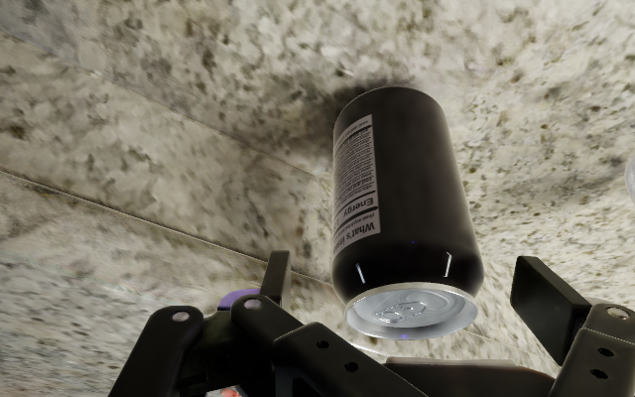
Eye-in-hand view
quick q: the black can @ <421, 256> farther from cam than the spot at <9, 3>?
[1] No
[2] Yes
[1]
quick q: the spot at <328, 286> farther from cam than the spot at <41, 238>?
[1] No
[2] Yes
[2]
quick q: the spot at <567, 47> farther from cam than the spot at <408, 269>?
[1] No
[2] Yes
[2]
quick q: the spot at <37, 252> farther from cam than the spot at <598, 114>?
[1] Yes
[2] No
[2]
What distance separates the spot at <41, 238> from the black can @ <421, 256>?
[1] 27 cm
[2] 15 cm
[2]
distance the spot at <567, 47> and the spot at <9, 3>
[1] 28 cm
[2] 17 cm
[1]
